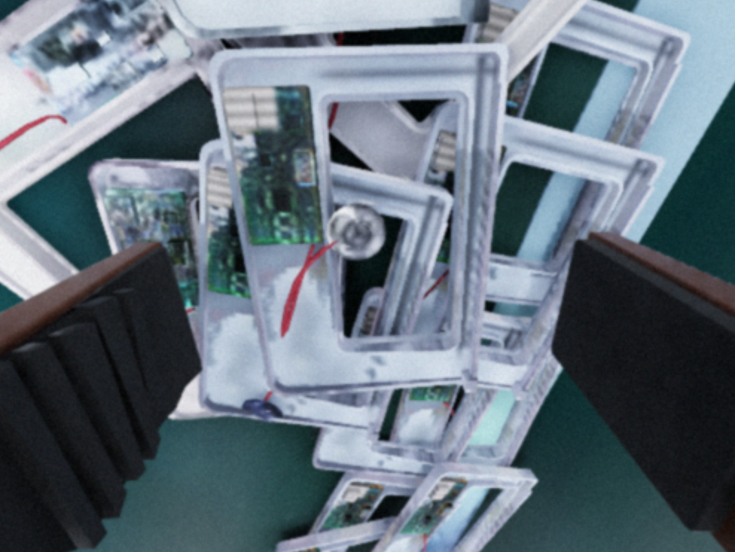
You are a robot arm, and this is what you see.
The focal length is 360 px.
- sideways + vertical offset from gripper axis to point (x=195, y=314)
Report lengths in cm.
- Left: 5.8 centimeters, down: 2.7 centimeters
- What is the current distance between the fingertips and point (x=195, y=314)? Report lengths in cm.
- Roughly 7.6 centimeters
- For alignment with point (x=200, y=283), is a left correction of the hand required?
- Yes
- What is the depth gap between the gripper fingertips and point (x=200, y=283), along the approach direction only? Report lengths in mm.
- Roughly 34 millimeters
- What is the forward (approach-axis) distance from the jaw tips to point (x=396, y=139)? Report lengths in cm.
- Roughly 4.5 centimeters
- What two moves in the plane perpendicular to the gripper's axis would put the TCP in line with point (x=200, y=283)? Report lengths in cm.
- Left: 5.1 centimeters, down: 1.2 centimeters
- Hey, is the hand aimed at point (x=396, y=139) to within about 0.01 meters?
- No
